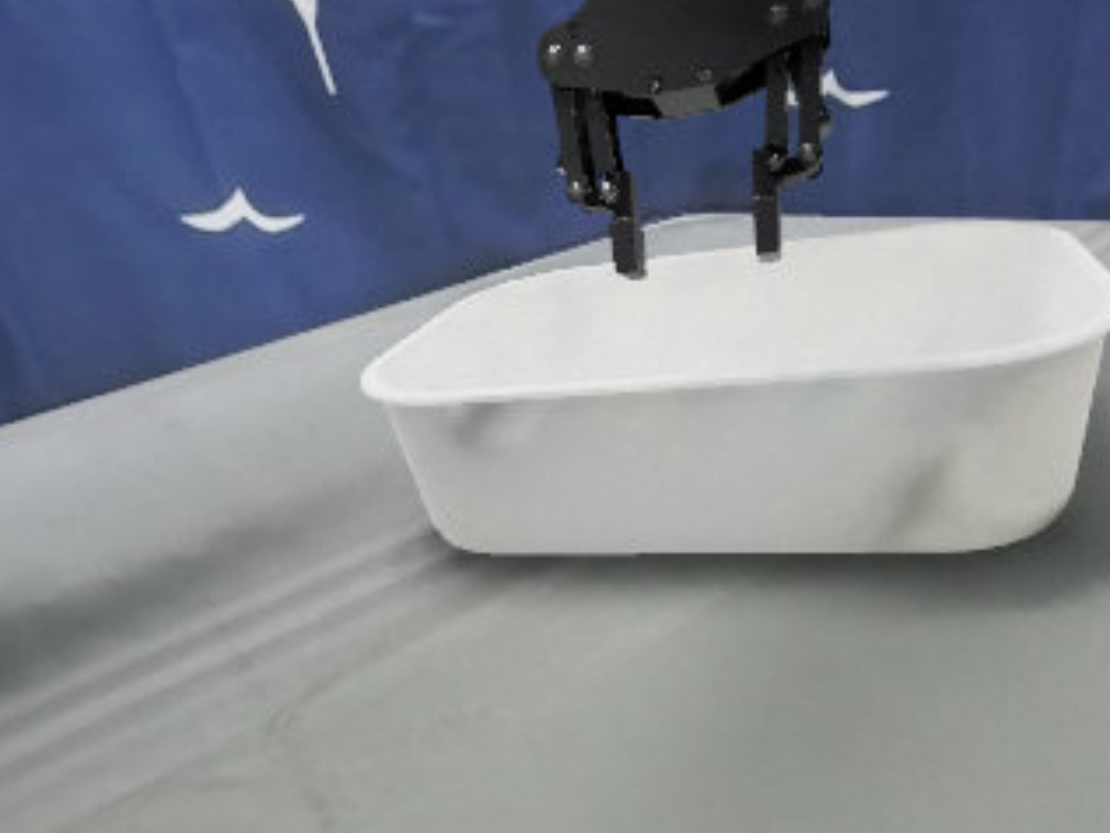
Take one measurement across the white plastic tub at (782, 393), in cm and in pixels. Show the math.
Real size ~ 21.2 cm
Edge pixels: (361, 386), (1091, 386)
Size in the image = 1091 - 361 = 730 px
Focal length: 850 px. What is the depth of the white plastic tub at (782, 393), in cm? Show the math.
Depth = focal length * real size / size in the image = 850 * 21.2 / 730 = 24.7 cm
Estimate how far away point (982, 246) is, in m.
0.33
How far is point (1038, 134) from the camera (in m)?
0.57
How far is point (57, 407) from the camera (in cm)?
60.2
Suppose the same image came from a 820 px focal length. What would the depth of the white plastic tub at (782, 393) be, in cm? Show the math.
Depth = focal length * real size / size in the image = 820 * 21.2 / 730 = 23.8 cm
